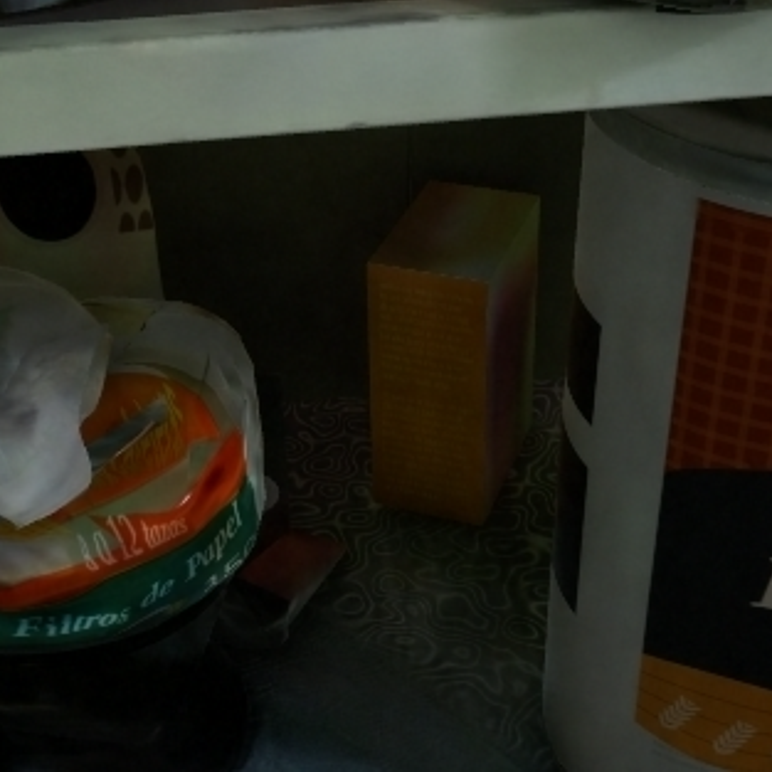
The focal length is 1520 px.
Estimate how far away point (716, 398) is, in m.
0.390
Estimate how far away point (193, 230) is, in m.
0.660
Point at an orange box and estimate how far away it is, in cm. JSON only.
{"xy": [452, 410], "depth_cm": 60.3}
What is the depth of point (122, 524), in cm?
41.3
